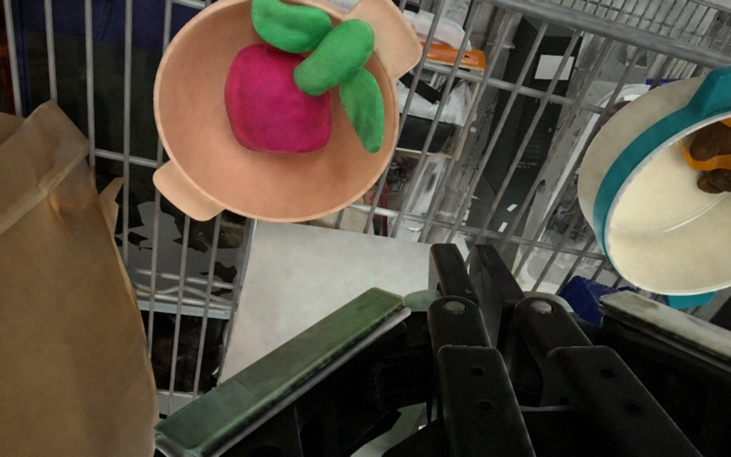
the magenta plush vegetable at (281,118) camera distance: 260 millimetres
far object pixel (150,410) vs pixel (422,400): pixel (150,410)
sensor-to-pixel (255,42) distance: 289 millimetres
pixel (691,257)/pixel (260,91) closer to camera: pixel (260,91)
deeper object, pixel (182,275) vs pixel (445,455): pixel (182,275)
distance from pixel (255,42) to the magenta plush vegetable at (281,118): 59 millimetres
